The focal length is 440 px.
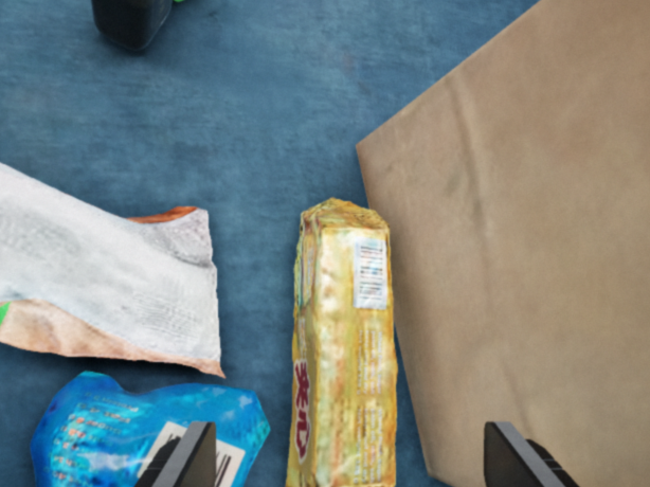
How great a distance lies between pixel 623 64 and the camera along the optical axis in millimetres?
150

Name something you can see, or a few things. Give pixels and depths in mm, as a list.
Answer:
- black bottle (122, 11): 231 mm
- gold snack pack (344, 331): 232 mm

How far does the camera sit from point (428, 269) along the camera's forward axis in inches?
10.08

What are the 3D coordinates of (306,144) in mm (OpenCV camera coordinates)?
(-13, -69, 300)

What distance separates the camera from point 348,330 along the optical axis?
0.764ft

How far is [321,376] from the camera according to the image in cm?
22.5

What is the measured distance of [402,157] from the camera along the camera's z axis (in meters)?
0.265

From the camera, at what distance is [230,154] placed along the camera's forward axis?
0.277 meters

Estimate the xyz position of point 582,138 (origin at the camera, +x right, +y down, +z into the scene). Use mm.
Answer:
(98, -40, 164)

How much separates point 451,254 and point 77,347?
189 mm

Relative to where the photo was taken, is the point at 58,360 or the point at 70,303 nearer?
the point at 70,303

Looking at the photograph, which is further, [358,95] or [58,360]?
[358,95]

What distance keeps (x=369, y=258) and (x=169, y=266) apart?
4.20 inches

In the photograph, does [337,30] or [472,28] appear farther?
[472,28]

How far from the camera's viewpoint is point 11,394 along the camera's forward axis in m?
0.212

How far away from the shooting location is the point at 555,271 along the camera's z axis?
0.181 m

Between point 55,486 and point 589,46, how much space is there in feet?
0.881

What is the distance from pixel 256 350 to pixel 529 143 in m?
0.182
